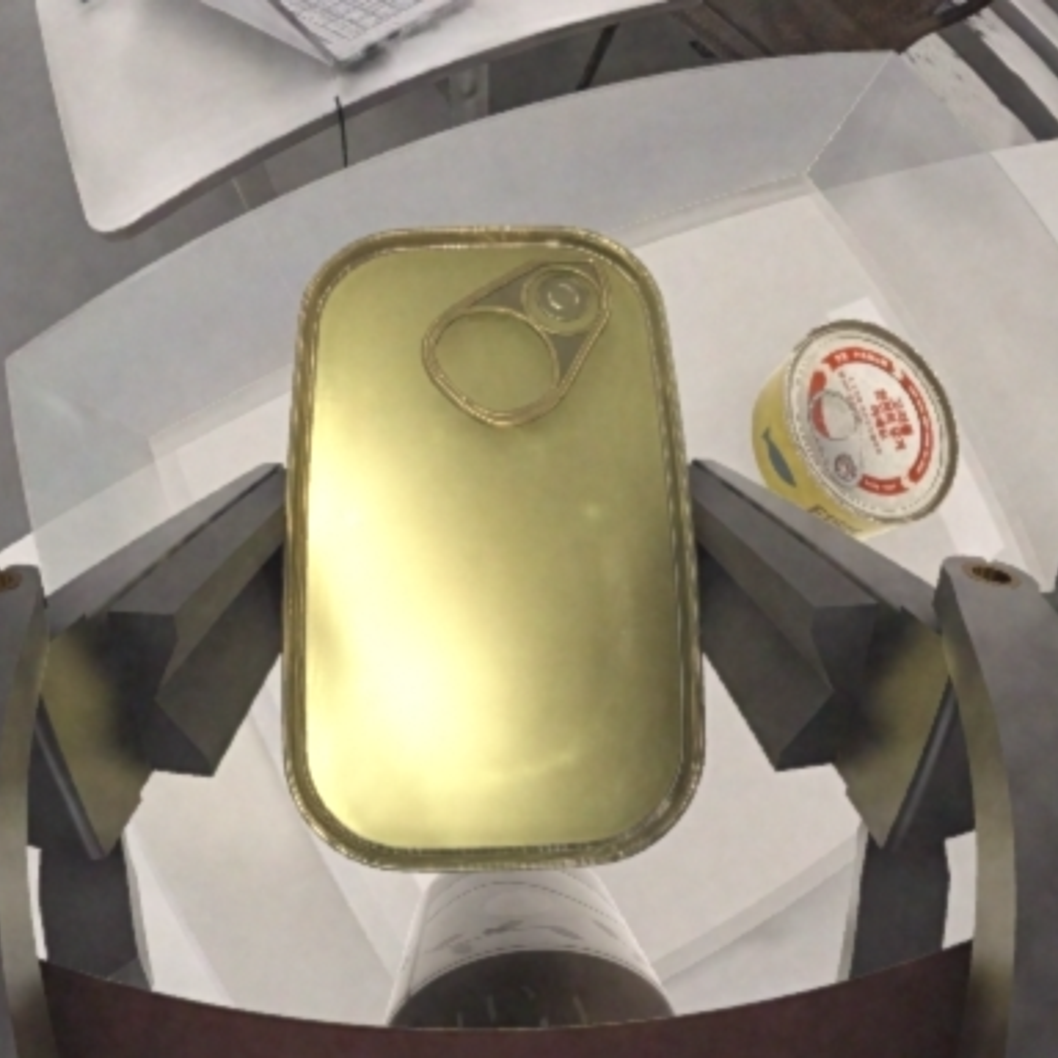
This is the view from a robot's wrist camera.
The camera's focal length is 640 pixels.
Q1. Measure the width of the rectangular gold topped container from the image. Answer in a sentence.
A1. I'd estimate 59 mm.

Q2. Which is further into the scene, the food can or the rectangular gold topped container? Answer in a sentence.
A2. The farther one is the food can.

